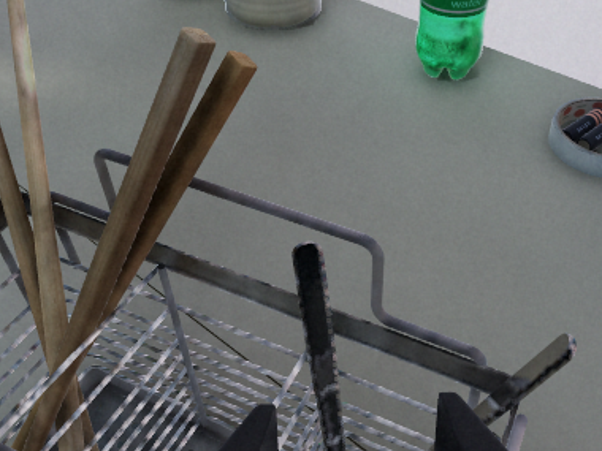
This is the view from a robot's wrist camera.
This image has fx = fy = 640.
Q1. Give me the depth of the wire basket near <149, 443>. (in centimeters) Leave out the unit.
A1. 31.5

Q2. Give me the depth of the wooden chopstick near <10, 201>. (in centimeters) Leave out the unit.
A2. 24.9

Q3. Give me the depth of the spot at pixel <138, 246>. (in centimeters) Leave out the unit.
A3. 20.7

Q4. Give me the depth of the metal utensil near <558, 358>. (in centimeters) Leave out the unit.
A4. 16.4

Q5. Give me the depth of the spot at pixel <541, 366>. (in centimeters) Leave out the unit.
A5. 17.0

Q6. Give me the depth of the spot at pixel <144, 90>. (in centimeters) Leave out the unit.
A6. 57.8

